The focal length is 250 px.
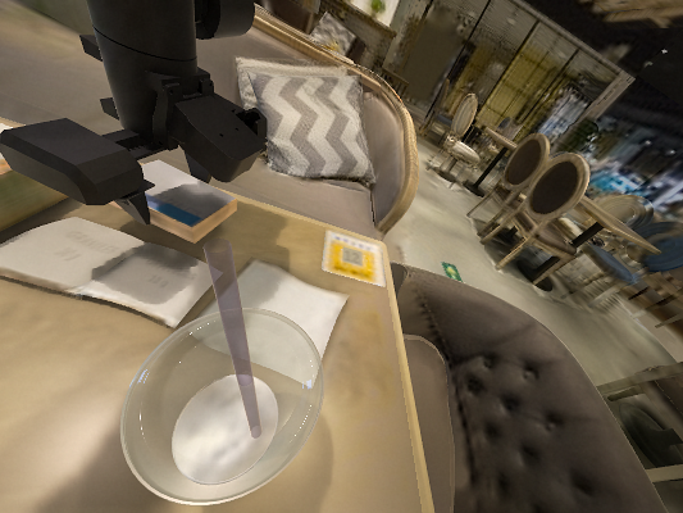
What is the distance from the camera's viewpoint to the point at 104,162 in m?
0.18

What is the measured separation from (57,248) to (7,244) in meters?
0.03

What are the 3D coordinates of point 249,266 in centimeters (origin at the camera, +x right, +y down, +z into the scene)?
(-11.3, 1.2, 31.6)

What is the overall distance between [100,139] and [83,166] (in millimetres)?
31

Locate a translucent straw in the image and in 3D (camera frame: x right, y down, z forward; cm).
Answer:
(223, 268), at (-3.9, 0.4, 8.6)

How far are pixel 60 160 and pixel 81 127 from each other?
40mm

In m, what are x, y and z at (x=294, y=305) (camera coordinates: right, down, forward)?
(-0.055, 0.058, 0.295)

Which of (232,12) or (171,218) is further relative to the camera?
(171,218)

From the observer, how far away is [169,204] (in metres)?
0.28

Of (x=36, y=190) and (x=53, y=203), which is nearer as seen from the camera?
(x=36, y=190)

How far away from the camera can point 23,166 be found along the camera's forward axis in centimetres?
18.0

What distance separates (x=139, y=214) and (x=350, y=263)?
0.824ft

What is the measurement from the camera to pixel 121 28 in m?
0.17

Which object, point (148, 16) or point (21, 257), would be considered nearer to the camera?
point (148, 16)

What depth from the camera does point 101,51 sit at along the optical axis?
7.23 inches

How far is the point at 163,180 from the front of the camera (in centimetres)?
29.7

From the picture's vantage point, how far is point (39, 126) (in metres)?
0.18

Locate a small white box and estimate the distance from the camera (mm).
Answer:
(187,205), 282 mm

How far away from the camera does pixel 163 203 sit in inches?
10.73
